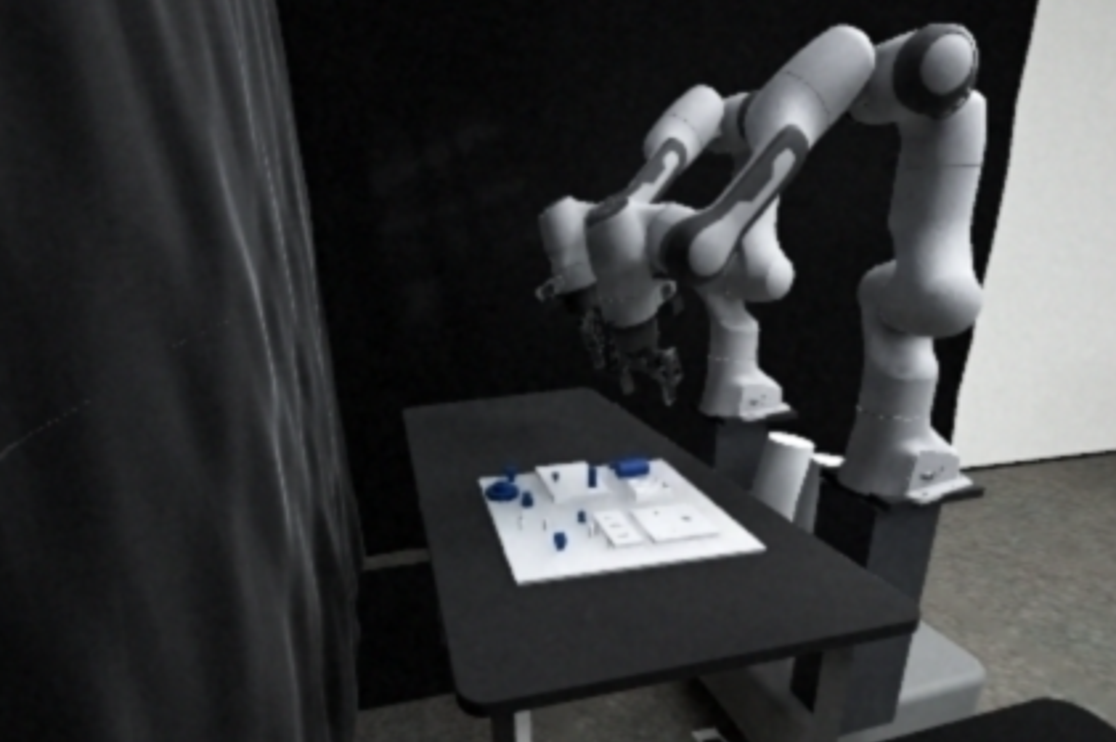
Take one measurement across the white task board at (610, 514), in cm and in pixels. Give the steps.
Actual size ≈ 38.9 cm
Edges: (495, 530), (713, 500)
Size in the image = sqrt((713 - 495)^2 + (530 - 500)^2) = 220 px
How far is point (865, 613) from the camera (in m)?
0.790
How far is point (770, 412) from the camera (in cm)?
154.2
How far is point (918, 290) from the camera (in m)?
0.933
